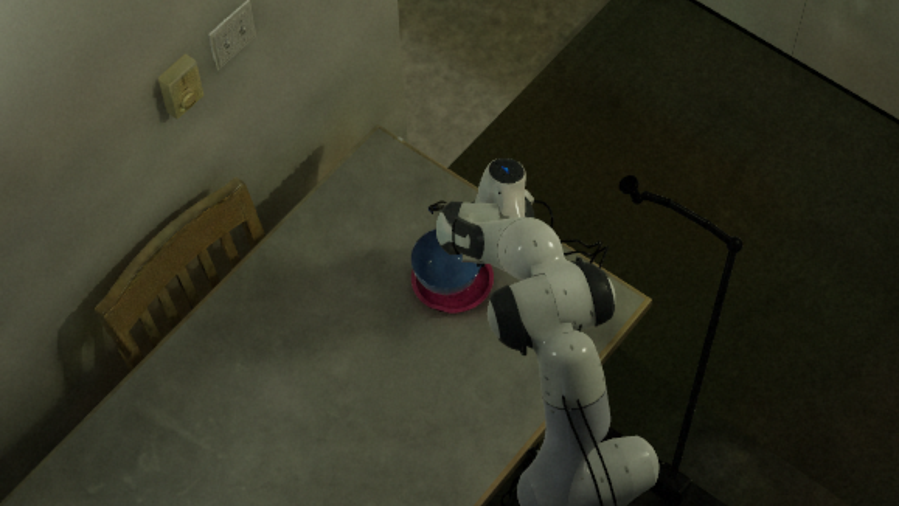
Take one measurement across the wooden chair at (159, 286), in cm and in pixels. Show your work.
Physical size ≈ 42.1 cm
Edges: (110, 336), (249, 197)
Size in pixels = √((249 - 110)² + (336 - 197)²) = 197 px
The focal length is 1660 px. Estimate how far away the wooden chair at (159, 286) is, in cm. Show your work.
Depth = focal length · physical size / size in pixels = 1660 · 42.1 / 197 = 354.8 cm
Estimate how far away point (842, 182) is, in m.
4.625
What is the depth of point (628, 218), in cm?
455.5
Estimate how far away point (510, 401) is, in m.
3.419
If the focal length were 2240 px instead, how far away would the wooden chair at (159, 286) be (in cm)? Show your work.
Depth = focal length · physical size / size in pixels = 2240 · 42.1 / 197 = 478.7 cm
